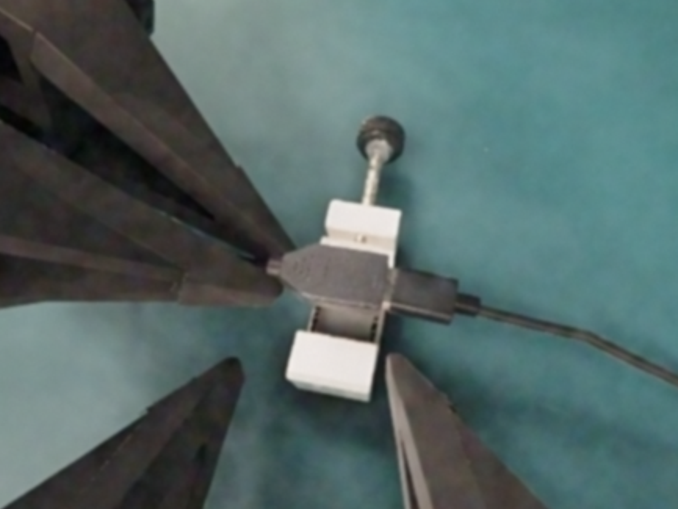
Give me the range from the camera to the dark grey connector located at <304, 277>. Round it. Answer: approximately 11 centimetres
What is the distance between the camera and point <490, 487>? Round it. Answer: approximately 7 centimetres
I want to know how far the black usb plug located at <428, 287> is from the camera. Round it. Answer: approximately 11 centimetres
